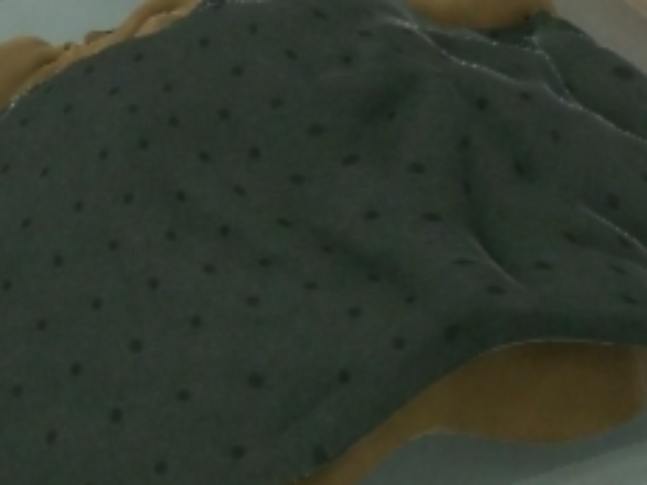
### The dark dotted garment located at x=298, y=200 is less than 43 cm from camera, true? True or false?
True.

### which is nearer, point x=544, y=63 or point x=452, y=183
Point x=452, y=183.

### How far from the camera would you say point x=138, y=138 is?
27.3 cm.

